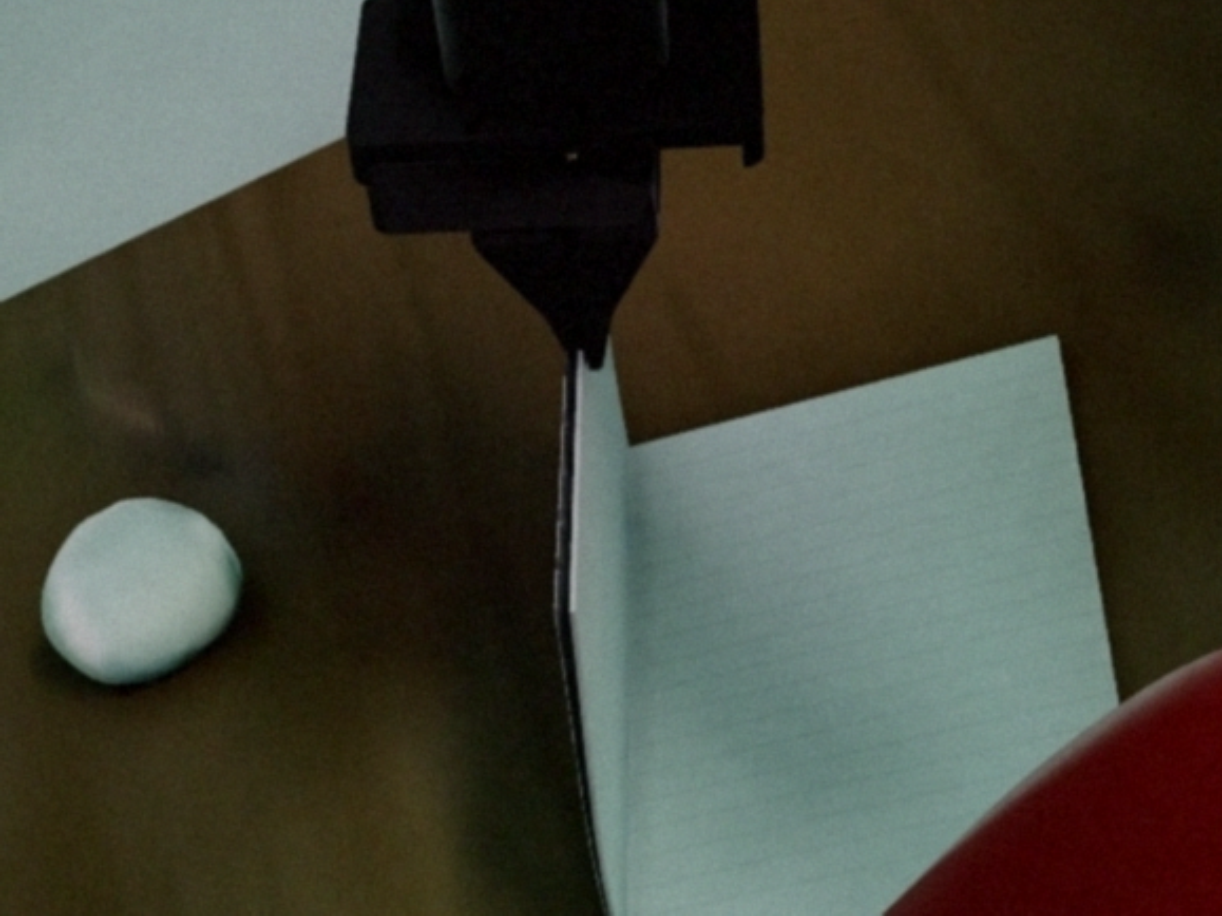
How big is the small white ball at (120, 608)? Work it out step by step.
Real size ≈ 6.5 cm
Edge pixels: (69, 660), (208, 521)
Size in the image = √((208 - 69)² + (660 - 521)²) = 197 px
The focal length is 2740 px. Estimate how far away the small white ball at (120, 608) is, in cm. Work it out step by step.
Distance = focal length · real size / size in the image = 2740 · 6.5 / 197 = 90.4 cm
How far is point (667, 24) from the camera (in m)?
0.693
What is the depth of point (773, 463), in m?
0.893
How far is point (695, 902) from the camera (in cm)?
77.8
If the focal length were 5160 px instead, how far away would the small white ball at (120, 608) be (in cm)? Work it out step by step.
Distance = focal length · real size / size in the image = 5160 · 6.5 / 197 = 170.3 cm
